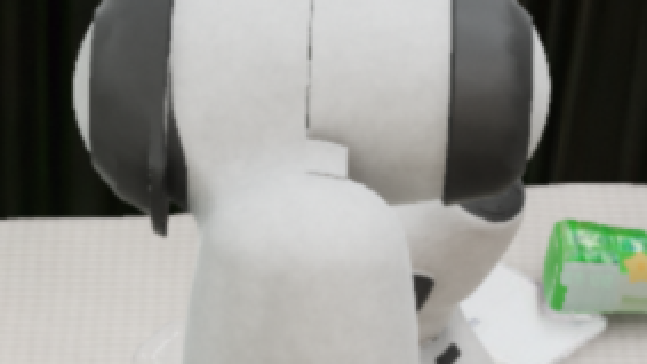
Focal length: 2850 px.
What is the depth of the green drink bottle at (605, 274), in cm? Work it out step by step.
Actual span ≈ 6.5 cm
Opposite edges: (605, 224), (605, 310)
Apparent span = 310 − 224 = 86 px
Distance = focal length × actual span / apparent span = 2850 × 6.5 / 86 = 215.4 cm
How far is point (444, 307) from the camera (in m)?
1.761
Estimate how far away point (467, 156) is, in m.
1.297
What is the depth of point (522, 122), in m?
1.295
